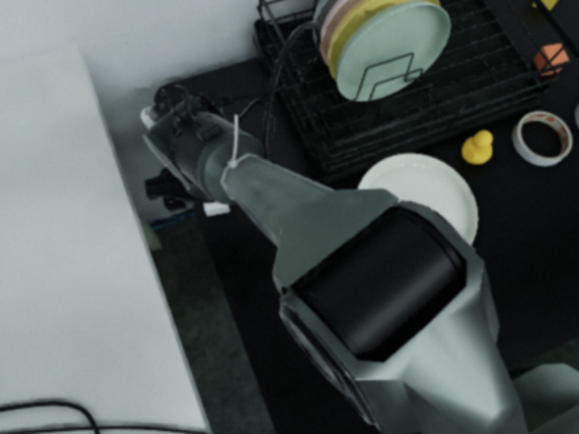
distance from camera to point column 529, row 196 = 76 cm
point column 529, row 196–the yellow rubber duck at pixel column 482, row 144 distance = 11 cm
closer: point column 404, row 384 or the yellow rubber duck at pixel column 482, row 144 = point column 404, row 384
point column 421, row 184 camera distance = 76 cm
point column 379, row 5 distance to camera = 68 cm
lens-to-point column 30, row 278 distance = 60 cm
point column 55, row 263 distance from lens = 61 cm
